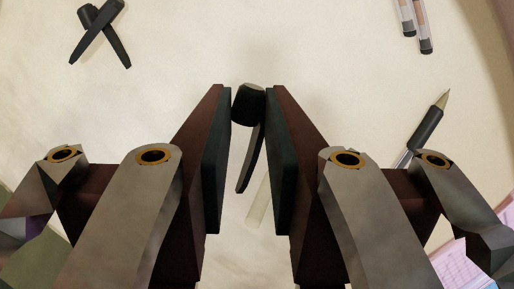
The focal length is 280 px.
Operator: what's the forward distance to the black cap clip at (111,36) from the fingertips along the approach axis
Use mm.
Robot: 52 mm
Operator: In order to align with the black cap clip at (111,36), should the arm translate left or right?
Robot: left
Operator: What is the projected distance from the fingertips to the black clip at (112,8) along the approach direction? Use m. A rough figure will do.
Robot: 0.05 m
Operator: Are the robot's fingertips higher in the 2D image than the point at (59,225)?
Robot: yes
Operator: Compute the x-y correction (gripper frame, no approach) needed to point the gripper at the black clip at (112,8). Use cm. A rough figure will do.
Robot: left 7 cm, up 5 cm
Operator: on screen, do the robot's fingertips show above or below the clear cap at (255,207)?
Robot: above
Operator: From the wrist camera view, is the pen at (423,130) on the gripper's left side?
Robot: no
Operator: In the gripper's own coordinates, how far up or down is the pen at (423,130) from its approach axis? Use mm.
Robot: down 24 mm
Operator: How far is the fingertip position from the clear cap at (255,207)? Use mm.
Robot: 99 mm
